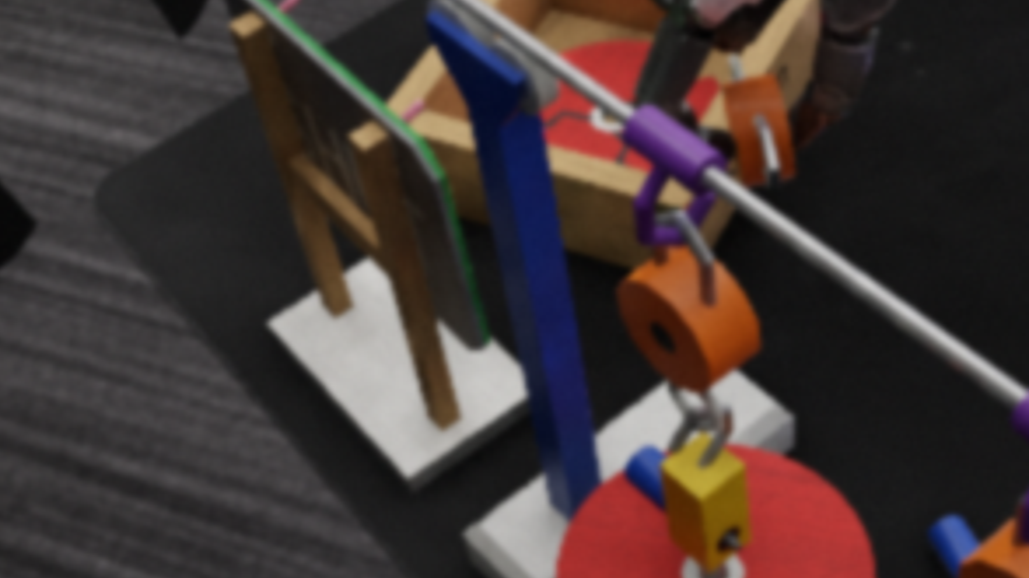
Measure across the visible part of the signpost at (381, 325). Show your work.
True size: about 19.1 cm
Edge pixels: (255, 107), (458, 459)
Size in pixels = sqrt((458 - 255)^2 + (459 - 107)^2) = 406 px
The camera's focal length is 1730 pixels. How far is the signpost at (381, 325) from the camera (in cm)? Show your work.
Distance from the camera = focal length * true size / size in pixels = 1730 * 19.1 / 406 = 81.4 cm
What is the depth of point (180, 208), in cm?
97.4
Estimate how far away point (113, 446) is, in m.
1.833
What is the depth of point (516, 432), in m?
0.838
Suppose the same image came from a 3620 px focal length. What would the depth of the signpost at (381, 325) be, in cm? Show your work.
Distance from the camera = focal length * true size / size in pixels = 3620 * 19.1 / 406 = 170.3 cm
